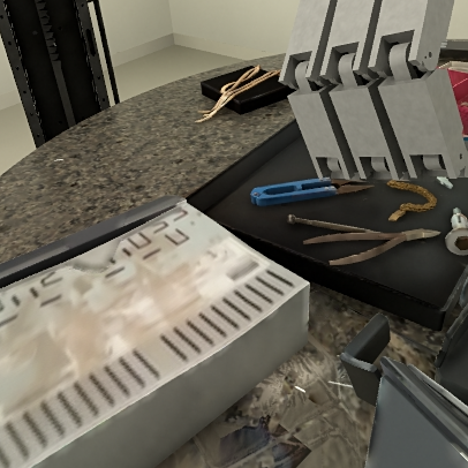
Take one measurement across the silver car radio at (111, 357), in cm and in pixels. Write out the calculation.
Physical size ≈ 15.1 cm
Endpoints: (27, 252), (182, 445)
Size in the image = √((182 − 27)² + (445 − 252)²) = 248 px
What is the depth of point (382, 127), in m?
0.286
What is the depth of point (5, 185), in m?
0.540
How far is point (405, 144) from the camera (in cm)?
28.4
